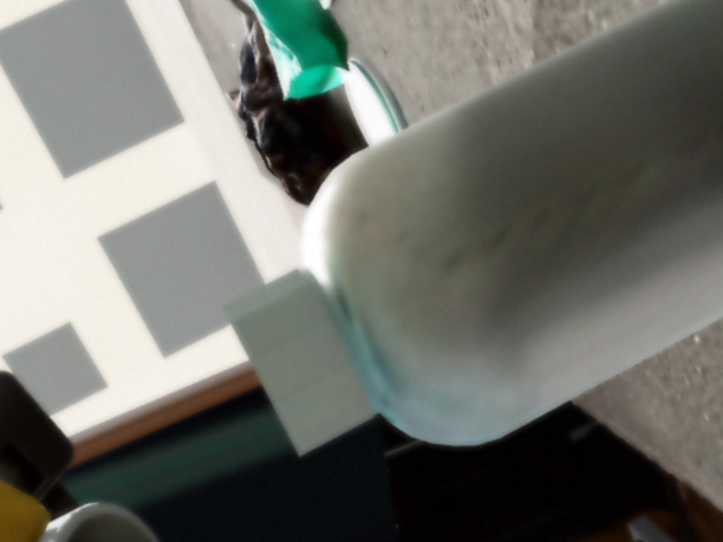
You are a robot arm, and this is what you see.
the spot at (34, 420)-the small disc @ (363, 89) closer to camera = the spot at (34, 420)
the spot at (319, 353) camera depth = 18.4 cm
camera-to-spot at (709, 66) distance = 18.5 cm
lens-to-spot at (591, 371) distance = 18.8 cm
